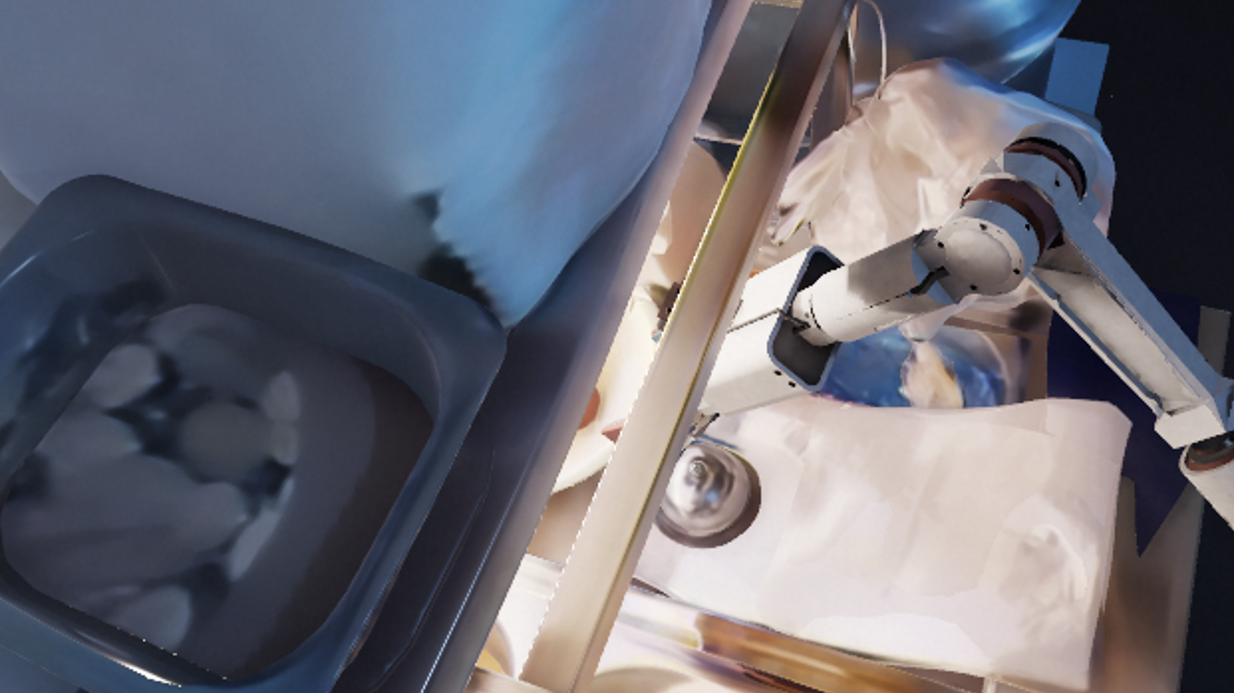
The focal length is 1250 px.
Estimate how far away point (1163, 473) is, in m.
0.83
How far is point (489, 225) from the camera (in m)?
0.36
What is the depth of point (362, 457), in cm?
36.5
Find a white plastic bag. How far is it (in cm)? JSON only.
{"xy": [928, 515], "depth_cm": 84.4}
